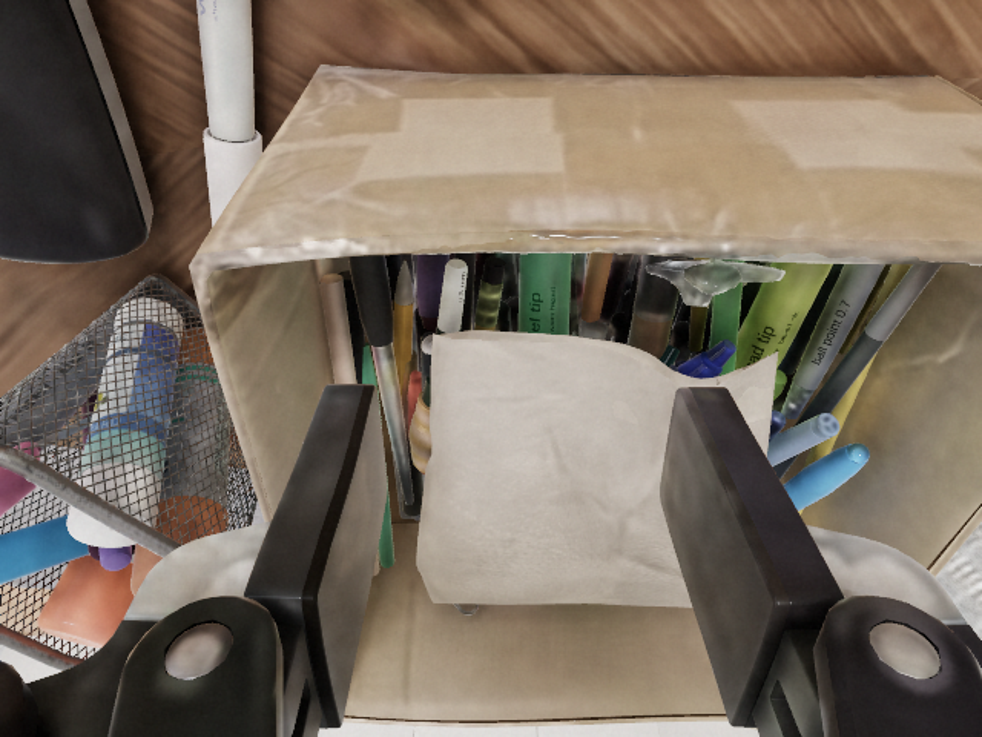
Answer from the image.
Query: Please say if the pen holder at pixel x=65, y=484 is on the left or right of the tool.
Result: left
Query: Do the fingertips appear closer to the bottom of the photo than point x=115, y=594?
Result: no
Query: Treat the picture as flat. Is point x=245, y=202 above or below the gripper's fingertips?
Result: above
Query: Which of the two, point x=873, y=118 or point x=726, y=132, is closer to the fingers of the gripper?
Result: point x=726, y=132
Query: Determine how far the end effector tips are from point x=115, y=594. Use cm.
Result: roughly 20.2cm
